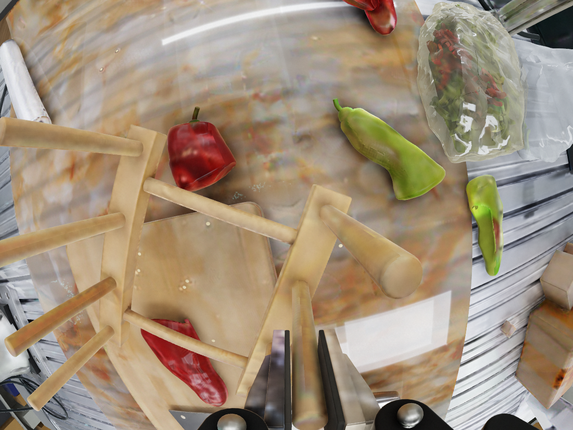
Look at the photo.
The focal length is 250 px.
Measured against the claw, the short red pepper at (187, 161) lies left.
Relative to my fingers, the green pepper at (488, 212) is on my right.
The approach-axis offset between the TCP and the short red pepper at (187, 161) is 11.1 centimetres.
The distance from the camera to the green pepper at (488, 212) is 19.0 centimetres.
